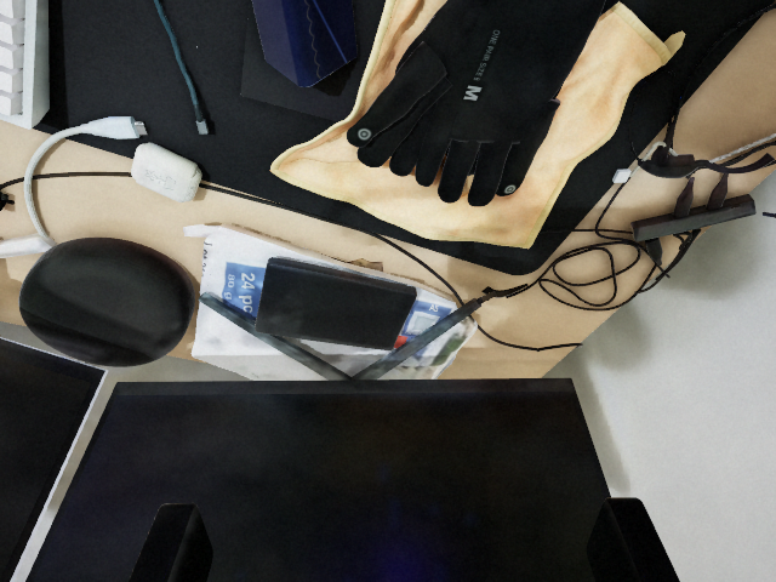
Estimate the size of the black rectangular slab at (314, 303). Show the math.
Actual size ≈ 16.7 cm
Endpoints: (260, 293), (406, 320)
Size in pixels = √((406 − 260)² + (320 − 293)²) = 148 px
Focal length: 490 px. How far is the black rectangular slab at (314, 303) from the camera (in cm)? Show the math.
Distance = focal length × actual size ÷ size in pixels = 490 × 16.7 ÷ 148 = 55.3 cm
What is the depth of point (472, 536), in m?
0.44
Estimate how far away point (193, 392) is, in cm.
54.9
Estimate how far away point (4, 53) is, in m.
0.37
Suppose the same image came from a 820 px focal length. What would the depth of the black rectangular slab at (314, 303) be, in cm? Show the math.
Distance = focal length × actual size ÷ size in pixels = 820 × 16.7 ÷ 148 = 92.5 cm
